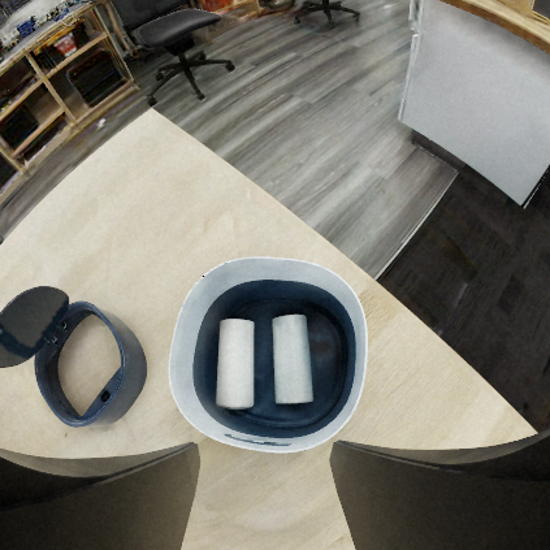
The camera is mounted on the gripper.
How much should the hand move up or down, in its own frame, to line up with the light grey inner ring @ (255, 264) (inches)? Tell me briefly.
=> Nudge it 1.1 inches up.
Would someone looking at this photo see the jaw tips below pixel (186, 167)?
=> Yes.
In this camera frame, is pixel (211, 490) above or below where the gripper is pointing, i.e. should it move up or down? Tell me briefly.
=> I'd say down.
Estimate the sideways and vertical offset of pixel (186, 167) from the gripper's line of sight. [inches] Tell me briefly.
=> Slide 4.0 inches to the left and 4.5 inches up.
